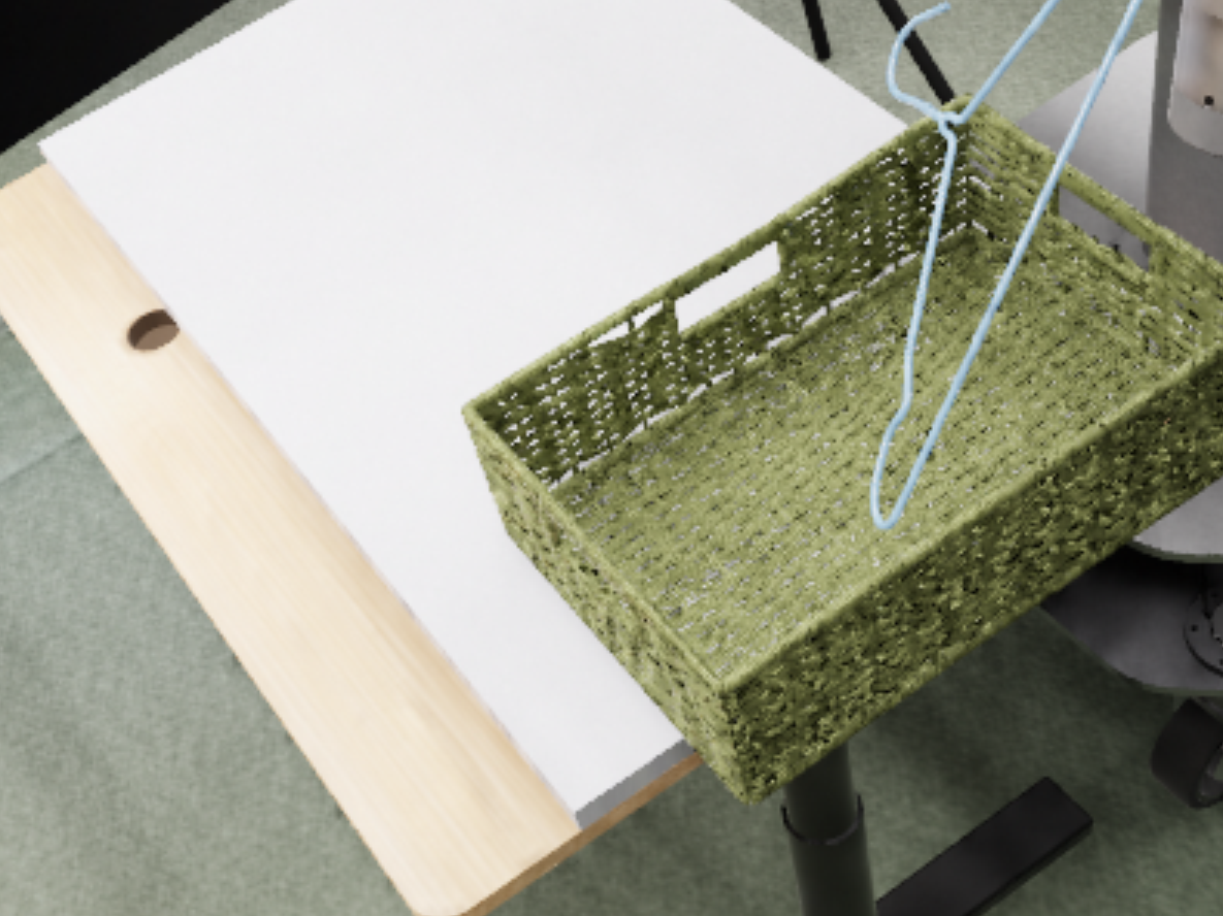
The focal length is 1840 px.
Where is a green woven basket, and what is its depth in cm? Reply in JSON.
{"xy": [843, 632], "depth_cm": 94.5}
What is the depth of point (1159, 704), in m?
1.687
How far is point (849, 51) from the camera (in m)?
2.344
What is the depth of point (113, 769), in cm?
188.5
